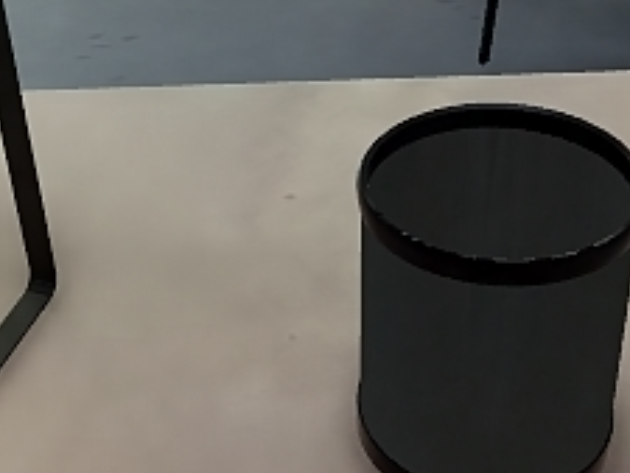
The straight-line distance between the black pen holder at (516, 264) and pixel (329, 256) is 17 centimeters.
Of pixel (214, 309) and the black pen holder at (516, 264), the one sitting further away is pixel (214, 309).
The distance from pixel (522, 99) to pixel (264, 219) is 14 centimeters.
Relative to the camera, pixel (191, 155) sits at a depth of 54 centimeters.
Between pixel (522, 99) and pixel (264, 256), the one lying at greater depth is pixel (522, 99).
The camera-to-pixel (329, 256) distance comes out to 48 centimeters.
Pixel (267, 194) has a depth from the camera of 52 centimeters.
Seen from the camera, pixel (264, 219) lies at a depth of 50 centimeters.
